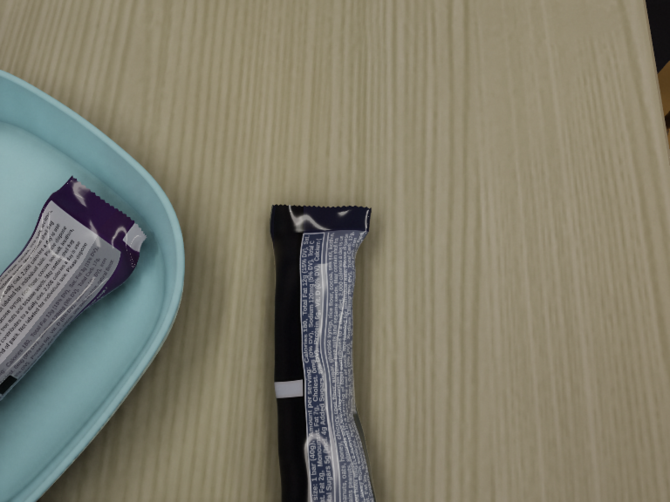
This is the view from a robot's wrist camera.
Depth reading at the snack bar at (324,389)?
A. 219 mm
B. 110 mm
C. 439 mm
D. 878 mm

A

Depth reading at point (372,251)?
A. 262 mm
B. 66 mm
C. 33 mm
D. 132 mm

A

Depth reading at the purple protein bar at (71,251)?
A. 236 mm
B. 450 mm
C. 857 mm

A

